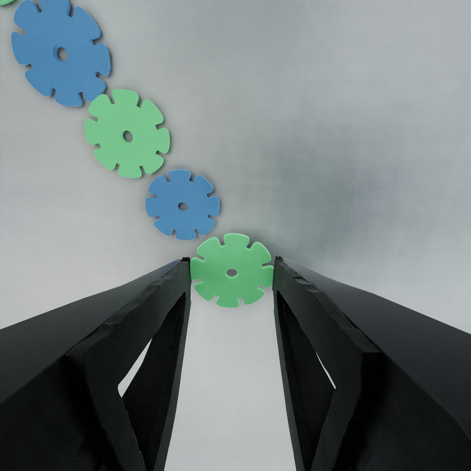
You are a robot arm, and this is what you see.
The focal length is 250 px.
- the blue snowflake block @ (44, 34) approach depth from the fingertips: 1.1 inches.
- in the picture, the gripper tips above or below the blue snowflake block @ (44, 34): Below.
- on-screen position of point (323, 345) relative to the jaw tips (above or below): Below.
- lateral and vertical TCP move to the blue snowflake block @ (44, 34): Left by 2.5 inches, up by 3.1 inches.
